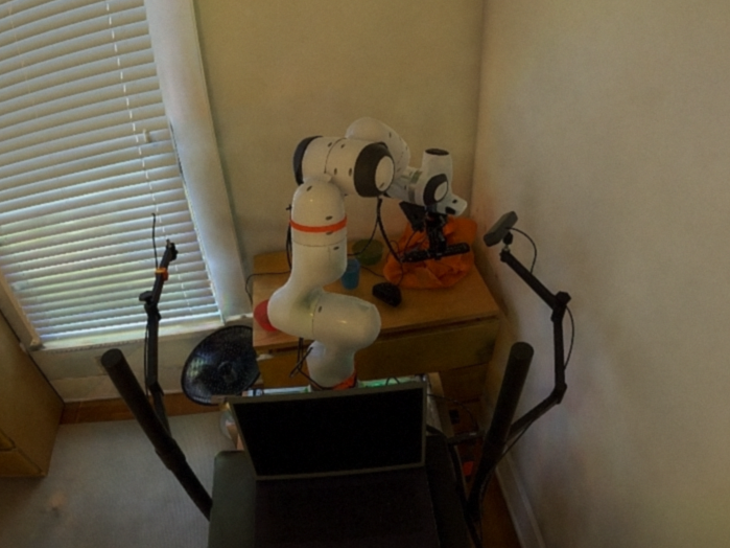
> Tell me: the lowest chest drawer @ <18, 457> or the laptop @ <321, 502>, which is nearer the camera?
laptop
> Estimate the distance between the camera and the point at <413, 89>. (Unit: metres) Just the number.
1.55
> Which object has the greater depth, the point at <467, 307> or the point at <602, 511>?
point at <467, 307>
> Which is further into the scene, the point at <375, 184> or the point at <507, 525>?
point at <507, 525>
